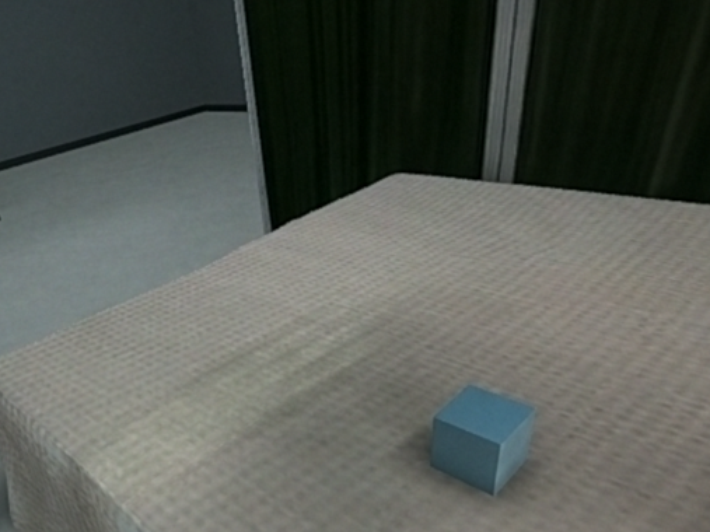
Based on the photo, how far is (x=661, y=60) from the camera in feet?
2.198

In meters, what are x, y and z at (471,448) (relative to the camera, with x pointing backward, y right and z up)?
(-0.280, 0.055, -0.092)

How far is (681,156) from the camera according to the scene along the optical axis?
681 millimetres

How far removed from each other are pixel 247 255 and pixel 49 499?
0.314 m

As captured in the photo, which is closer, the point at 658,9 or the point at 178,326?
the point at 178,326

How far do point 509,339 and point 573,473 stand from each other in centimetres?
13.3

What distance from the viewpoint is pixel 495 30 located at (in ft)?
2.449

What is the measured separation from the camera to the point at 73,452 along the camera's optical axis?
0.309 metres

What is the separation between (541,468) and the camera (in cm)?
30.1

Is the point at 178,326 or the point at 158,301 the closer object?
the point at 178,326

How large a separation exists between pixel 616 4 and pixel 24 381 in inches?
26.59

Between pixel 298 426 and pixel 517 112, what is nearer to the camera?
pixel 298 426

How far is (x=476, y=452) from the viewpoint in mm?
278

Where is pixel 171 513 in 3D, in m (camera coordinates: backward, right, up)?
(-0.266, -0.097, -0.131)

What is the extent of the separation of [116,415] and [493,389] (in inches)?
9.69

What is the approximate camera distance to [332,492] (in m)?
0.282

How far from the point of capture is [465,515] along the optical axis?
0.270 metres

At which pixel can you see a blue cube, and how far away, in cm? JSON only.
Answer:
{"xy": [486, 420], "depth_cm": 28.4}
